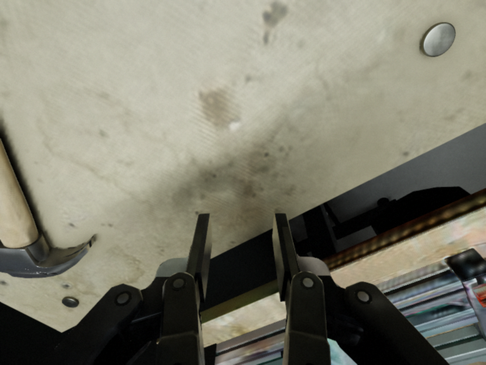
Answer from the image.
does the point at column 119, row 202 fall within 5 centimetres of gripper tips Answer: No
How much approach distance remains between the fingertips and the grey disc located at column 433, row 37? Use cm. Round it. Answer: 4 centimetres
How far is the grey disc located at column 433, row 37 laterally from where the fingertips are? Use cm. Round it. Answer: 9 centimetres right
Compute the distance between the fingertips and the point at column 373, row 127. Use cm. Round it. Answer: 10 centimetres
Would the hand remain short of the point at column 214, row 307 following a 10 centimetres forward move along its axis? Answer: Yes
